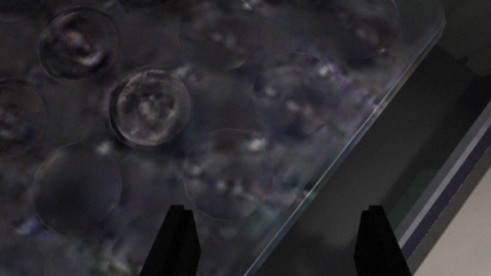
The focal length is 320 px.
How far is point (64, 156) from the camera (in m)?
0.183
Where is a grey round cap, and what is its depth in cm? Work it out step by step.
Pixel: (154, 117)
Edge pixels: (124, 135), (180, 79)
Apparent size = √((180 - 124)² + (135 - 79)²) = 79 px
True size ≈ 4.5 cm
Depth = focal length · true size / apparent size = 320 · 4.5 / 79 = 18.2 cm
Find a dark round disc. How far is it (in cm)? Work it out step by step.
Pixel: (14, 133)
Edge pixels: (6, 83), (6, 158)
Apparent size = 158 - 83 = 75 px
True size ≈ 4.4 cm
Depth = focal length · true size / apparent size = 320 · 4.4 / 75 = 18.8 cm
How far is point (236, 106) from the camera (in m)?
0.186
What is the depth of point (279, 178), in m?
0.178
